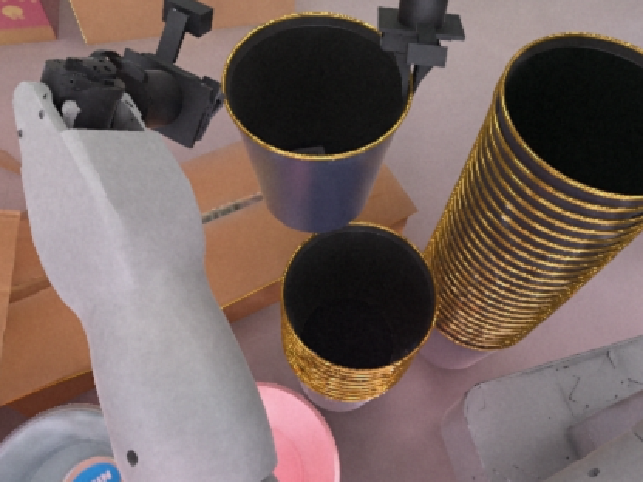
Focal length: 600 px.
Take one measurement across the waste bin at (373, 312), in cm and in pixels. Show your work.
True size ≈ 24.6 cm
Edge pixels: (286, 322), (434, 274)
Apparent size = √((434 − 286)² + (322 − 274)²) = 156 px
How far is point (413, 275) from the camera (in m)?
1.01
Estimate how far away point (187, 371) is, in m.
0.40
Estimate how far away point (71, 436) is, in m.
1.06
